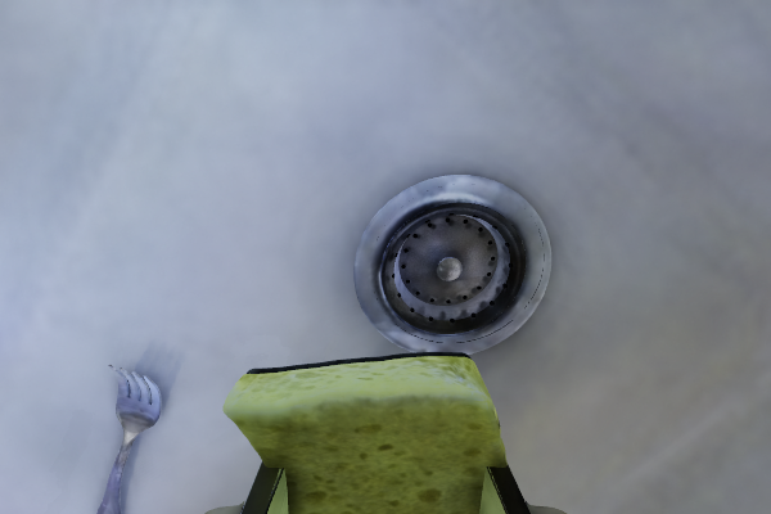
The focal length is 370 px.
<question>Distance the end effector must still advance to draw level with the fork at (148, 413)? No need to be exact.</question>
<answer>Approx. 10 centimeters.</answer>
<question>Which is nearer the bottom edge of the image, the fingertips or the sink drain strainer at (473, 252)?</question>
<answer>The fingertips.</answer>
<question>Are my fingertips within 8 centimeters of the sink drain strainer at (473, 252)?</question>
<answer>No.</answer>
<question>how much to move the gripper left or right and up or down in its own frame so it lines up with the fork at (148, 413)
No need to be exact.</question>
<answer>Left: 15 centimeters and down: 6 centimeters.</answer>
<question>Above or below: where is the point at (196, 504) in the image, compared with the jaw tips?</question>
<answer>Below.</answer>
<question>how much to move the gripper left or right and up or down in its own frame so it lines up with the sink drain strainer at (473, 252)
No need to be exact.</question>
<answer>Right: 6 centimeters and up: 4 centimeters.</answer>
